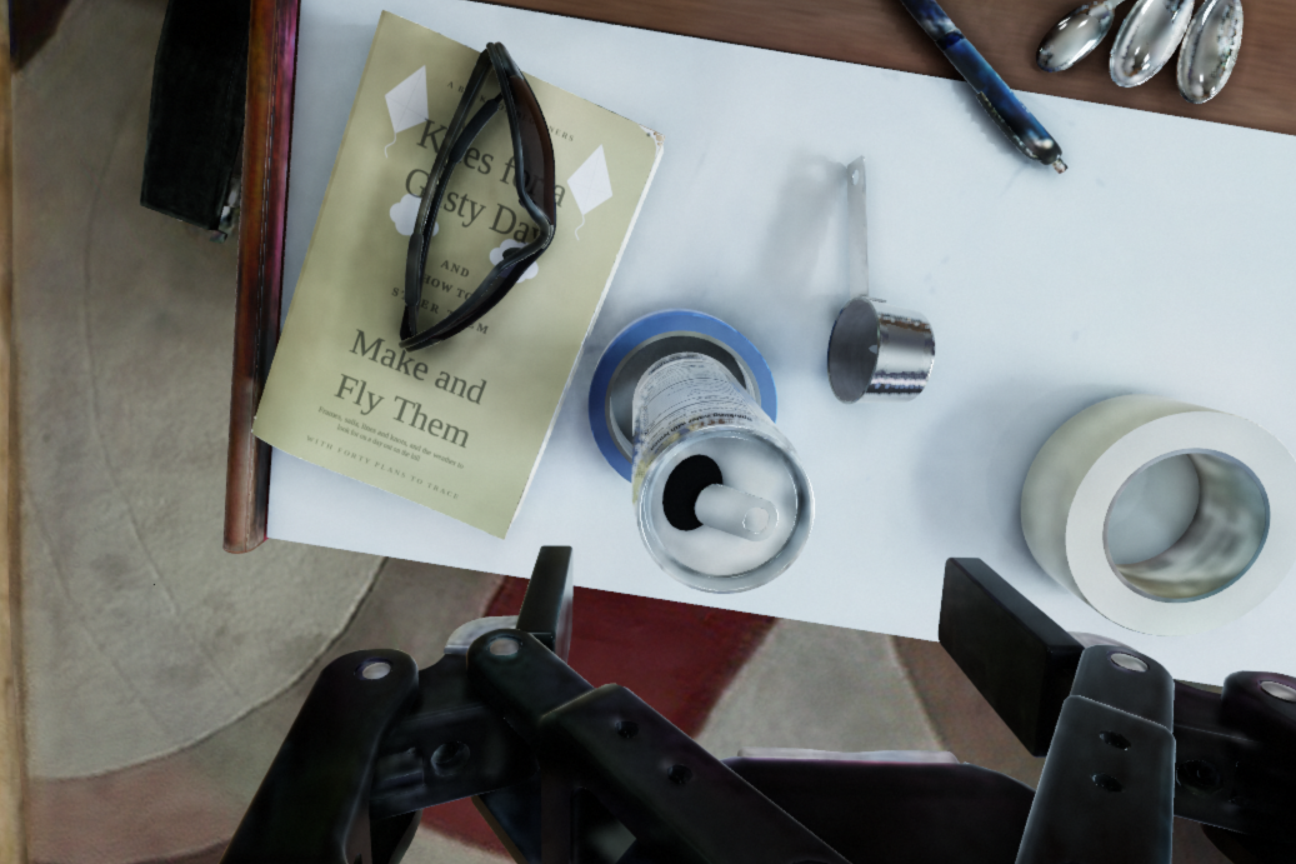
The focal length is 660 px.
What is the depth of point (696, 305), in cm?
34.2
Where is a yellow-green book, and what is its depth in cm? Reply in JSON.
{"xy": [418, 425], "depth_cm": 32.1}
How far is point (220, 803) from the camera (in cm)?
85.9
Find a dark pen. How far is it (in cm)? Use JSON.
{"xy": [985, 85], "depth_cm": 31.3}
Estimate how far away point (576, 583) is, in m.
0.371
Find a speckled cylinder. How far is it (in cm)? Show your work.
Position in the image: (702, 439)
Edge pixels: (632, 473), (807, 473)
Apparent size = 807 − 632 = 175 px
True size ≈ 5.3 cm
Distance = focal length × true size / apparent size = 660 × 5.3 / 175 = 20.0 cm
